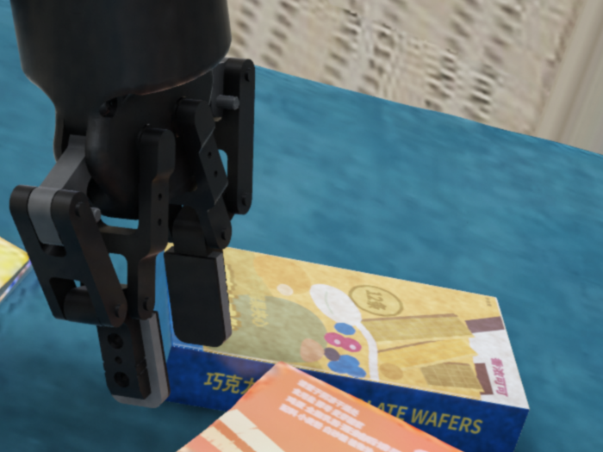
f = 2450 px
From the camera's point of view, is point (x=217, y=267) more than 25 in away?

yes

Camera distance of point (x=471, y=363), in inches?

40 in

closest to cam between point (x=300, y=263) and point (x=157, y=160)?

point (x=157, y=160)

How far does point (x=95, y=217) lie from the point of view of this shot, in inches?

33 in

